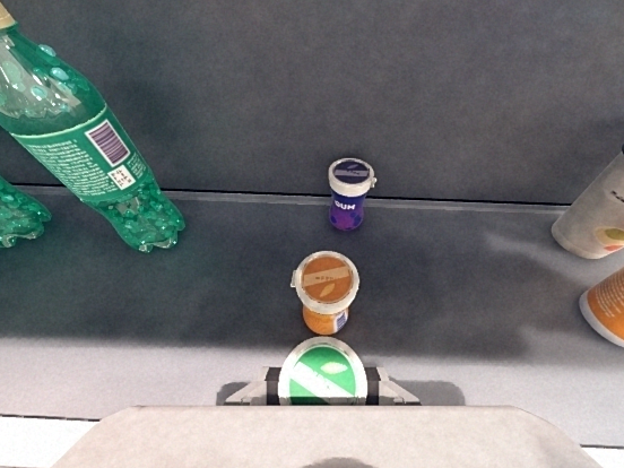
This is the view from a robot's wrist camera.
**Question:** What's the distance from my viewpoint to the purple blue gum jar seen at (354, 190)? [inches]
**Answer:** 10.4 in.

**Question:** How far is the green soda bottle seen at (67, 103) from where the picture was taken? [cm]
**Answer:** 18.3 cm.

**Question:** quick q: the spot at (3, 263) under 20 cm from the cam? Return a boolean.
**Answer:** False

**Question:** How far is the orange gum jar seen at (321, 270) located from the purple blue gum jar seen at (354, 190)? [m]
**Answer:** 0.105 m.

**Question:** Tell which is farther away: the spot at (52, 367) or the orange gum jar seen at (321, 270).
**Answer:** The spot at (52, 367).

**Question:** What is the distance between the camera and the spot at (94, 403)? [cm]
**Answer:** 23.1 cm.

